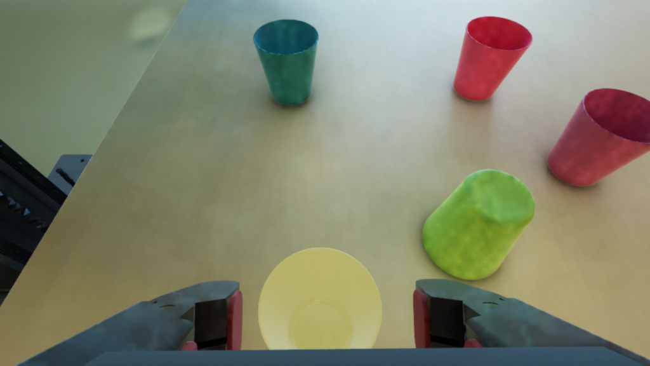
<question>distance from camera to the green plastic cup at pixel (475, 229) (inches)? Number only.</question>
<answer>9.6</answer>
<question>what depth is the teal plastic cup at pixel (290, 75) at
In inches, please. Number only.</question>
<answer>14.8</answer>
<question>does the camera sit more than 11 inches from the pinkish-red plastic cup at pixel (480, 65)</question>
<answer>yes</answer>
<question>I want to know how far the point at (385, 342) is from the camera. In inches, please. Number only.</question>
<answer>10.3</answer>
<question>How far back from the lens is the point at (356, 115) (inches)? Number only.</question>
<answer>16.4</answer>
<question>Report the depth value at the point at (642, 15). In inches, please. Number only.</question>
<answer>22.5</answer>
